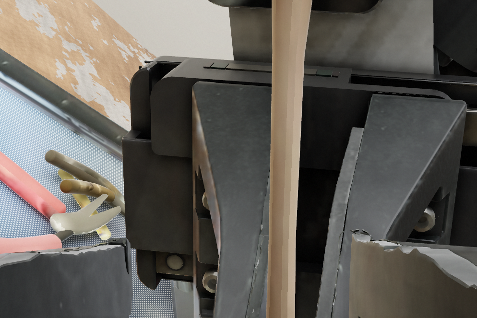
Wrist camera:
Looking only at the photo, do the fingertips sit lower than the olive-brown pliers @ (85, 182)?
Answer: Yes.
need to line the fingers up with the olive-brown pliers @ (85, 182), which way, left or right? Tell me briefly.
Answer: Left, no doubt.
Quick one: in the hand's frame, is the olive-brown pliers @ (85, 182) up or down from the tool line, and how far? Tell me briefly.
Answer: You'd move 13.4 cm down.
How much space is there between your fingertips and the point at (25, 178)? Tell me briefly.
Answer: approx 41.4 cm
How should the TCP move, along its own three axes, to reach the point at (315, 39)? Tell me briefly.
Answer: You'd move 1.5 cm right, 2.0 cm up and 9.3 cm forward.
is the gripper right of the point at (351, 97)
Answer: No.
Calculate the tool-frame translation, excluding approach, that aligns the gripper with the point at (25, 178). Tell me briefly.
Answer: Move 16.3 cm left and 11.7 cm down.
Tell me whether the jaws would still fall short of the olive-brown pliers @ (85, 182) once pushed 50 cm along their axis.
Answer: No.
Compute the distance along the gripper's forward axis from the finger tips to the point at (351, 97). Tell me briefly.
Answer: Approximately 6.6 cm.
